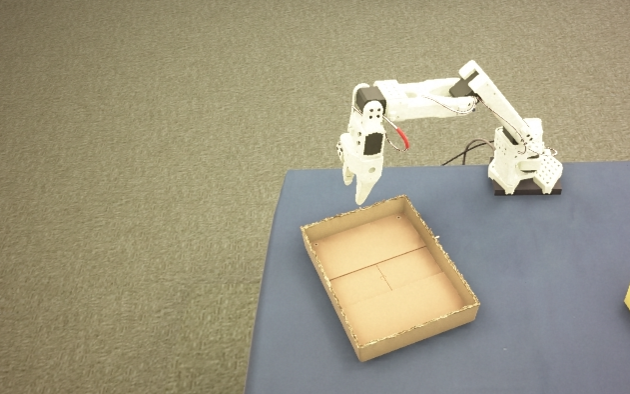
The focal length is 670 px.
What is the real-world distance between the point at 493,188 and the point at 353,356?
369mm

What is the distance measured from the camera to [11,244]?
214.2cm

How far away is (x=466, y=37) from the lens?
9.015 feet

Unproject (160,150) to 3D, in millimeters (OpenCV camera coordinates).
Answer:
(-550, -165, 2414)

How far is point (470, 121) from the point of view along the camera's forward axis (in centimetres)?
235.0

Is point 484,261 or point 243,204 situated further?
point 243,204

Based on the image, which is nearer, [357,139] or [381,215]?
[357,139]

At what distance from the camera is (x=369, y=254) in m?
0.970

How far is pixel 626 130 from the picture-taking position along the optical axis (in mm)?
2230

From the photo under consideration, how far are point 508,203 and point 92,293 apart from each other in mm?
1351

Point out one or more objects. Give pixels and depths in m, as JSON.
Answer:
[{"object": "brown cardboard box", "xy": [416, 297], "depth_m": 0.905}]

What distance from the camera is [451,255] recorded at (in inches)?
37.84

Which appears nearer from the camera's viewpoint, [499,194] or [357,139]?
[357,139]

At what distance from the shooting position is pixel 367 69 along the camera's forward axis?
265.2 centimetres

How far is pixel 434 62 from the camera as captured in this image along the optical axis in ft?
8.661

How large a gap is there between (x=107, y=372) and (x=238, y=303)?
38.2cm

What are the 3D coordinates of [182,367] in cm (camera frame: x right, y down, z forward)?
(-34.3, 44.0, 174.0)

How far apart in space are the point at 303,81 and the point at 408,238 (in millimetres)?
1741
